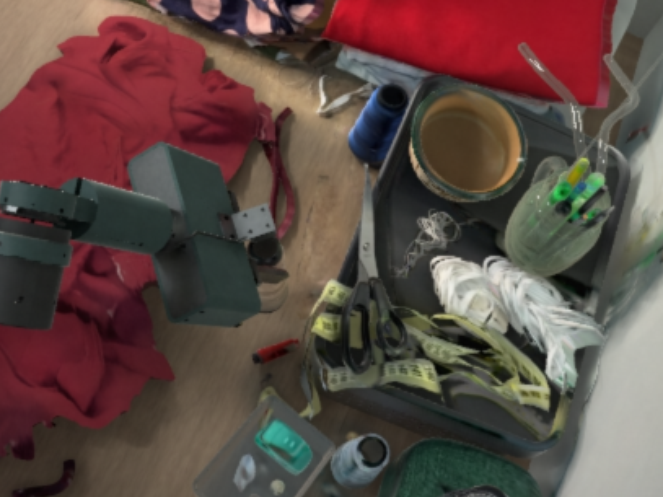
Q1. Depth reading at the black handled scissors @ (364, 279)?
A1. 927 millimetres.

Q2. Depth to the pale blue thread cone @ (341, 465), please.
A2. 951 millimetres.

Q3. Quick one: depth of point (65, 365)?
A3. 949 millimetres.

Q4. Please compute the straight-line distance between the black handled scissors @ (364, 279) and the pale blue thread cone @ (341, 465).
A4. 187 millimetres.

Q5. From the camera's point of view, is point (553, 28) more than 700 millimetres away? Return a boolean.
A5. True

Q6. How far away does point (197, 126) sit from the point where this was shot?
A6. 1104 millimetres.

